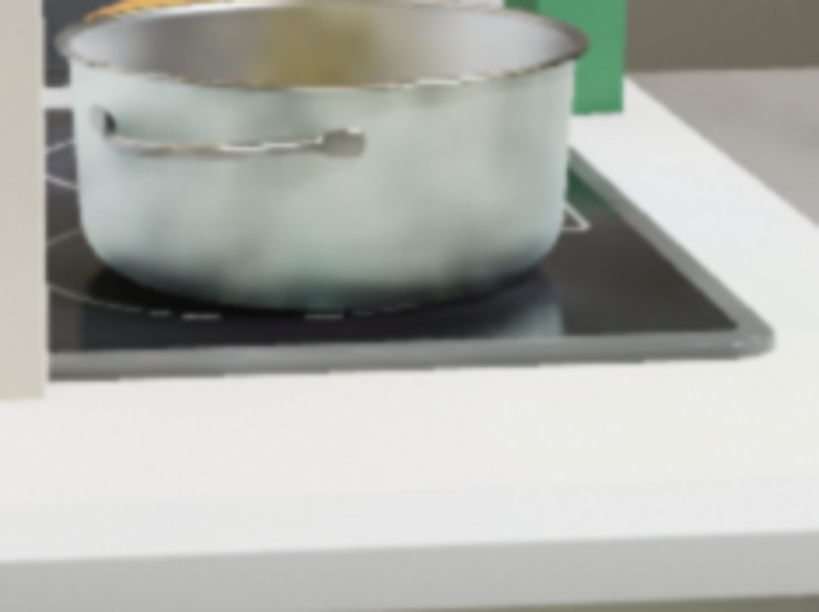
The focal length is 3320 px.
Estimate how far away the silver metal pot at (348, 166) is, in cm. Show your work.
Physical span ≈ 10.8 cm
Edge pixels: (77, 153), (567, 153)
Span in the image = 567 - 77 = 490 px
Distance from the camera = focal length × physical span / span in the image = 3320 × 10.8 / 490 = 73.2 cm
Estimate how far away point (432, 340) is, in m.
0.69
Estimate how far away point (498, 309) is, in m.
0.72
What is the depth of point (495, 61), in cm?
79.3
